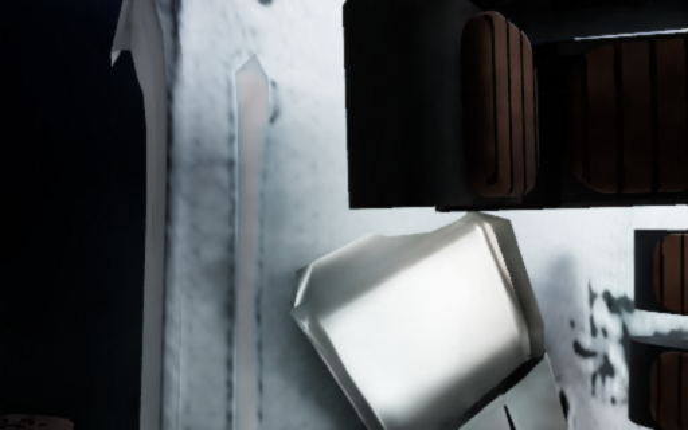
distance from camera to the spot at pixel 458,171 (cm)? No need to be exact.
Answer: about 5 cm
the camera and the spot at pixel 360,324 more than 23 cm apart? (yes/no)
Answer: no
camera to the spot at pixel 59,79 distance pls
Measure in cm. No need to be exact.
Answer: about 84 cm
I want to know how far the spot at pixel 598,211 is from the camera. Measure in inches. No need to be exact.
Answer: about 6 in
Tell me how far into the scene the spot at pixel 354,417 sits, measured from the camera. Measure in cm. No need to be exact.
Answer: about 11 cm
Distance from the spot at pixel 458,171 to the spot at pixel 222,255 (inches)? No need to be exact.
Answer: about 3 in
